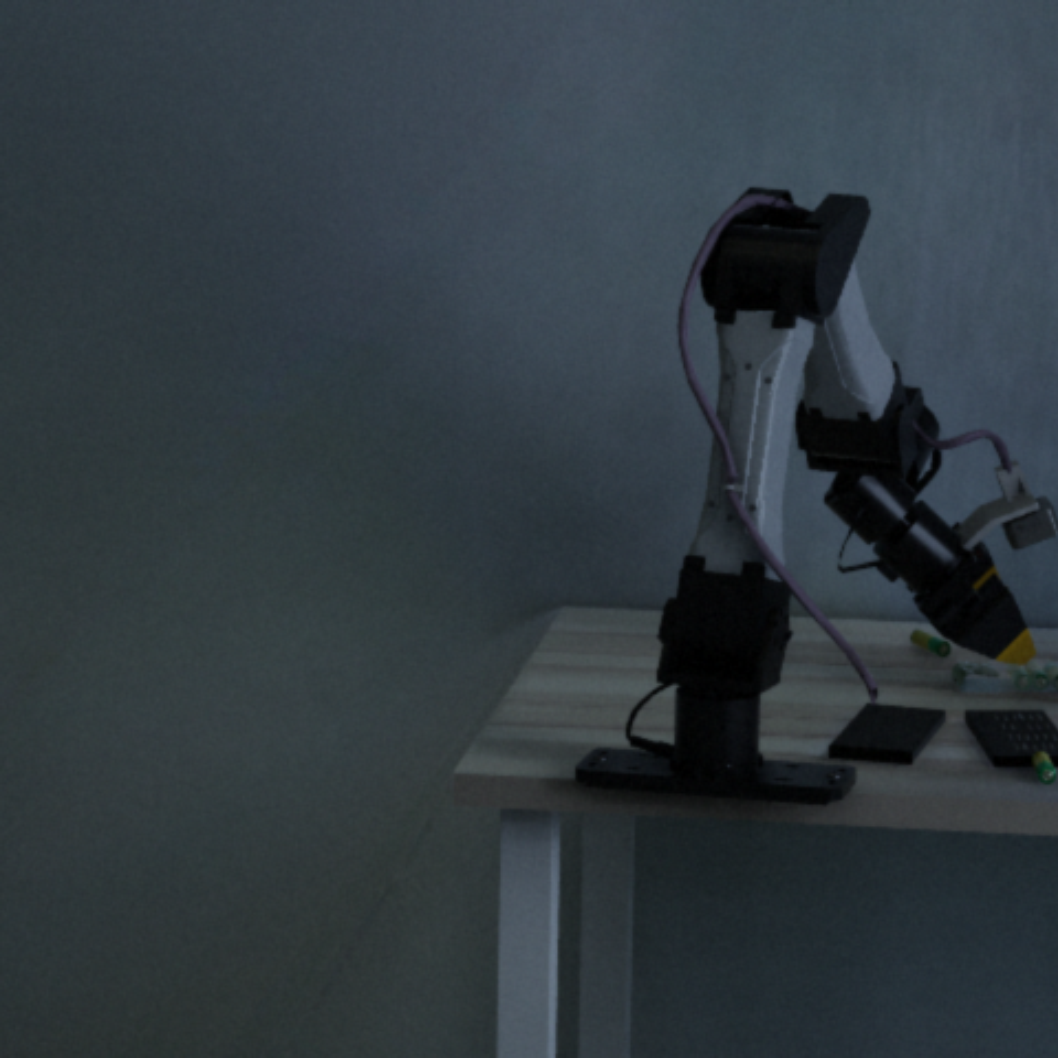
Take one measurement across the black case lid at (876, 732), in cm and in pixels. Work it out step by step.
Physical size ≈ 6.9 cm
Opposite edges: (842, 730), (932, 737)
Size in pixels = sqrt((932 - 842)^2 + (737 - 730)^2) = 90 px
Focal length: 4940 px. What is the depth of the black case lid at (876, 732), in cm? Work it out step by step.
Depth = focal length * physical size / size in pixels = 4940 * 6.9 / 90 = 378.7 cm
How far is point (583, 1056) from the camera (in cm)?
421.3
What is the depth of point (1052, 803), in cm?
360.4
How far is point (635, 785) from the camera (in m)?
3.605
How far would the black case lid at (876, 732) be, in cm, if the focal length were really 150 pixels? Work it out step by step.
Depth = focal length * physical size / size in pixels = 150 * 6.9 / 90 = 11.5 cm
